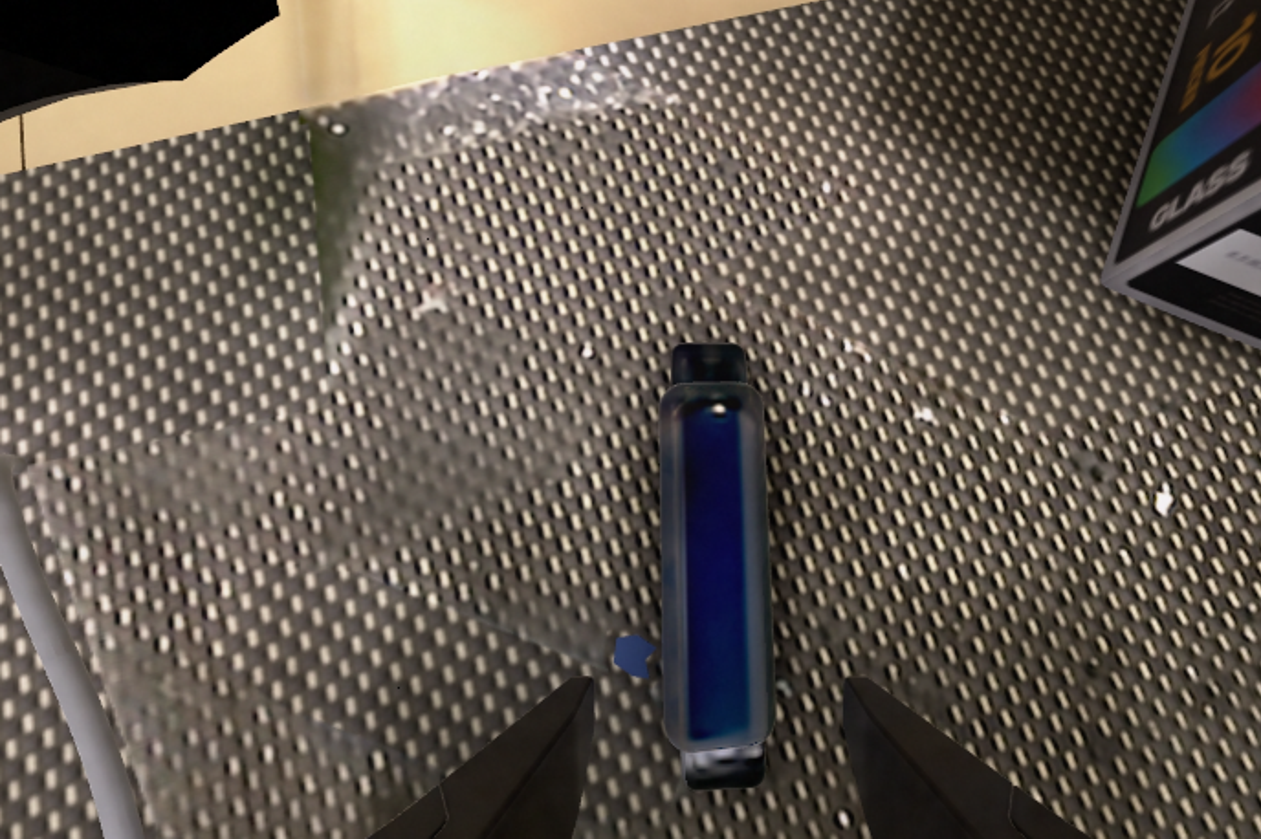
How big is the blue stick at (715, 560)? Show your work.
Actual size ≈ 11.1 cm
Edge pixels: (710, 342), (722, 789)
Size in the image = √((722 - 710)² + (789 - 342)²) = 447 px
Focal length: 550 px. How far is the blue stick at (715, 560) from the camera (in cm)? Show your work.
Distance from the camera = focal length · actual size / size in the image = 550 · 11.1 / 447 = 13.7 cm
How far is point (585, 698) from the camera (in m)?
0.094
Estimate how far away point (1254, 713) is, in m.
0.151
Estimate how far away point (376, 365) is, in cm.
16.1
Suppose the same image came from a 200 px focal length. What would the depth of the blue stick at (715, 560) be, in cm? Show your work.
Distance from the camera = focal length · actual size / size in the image = 200 · 11.1 / 447 = 5.0 cm
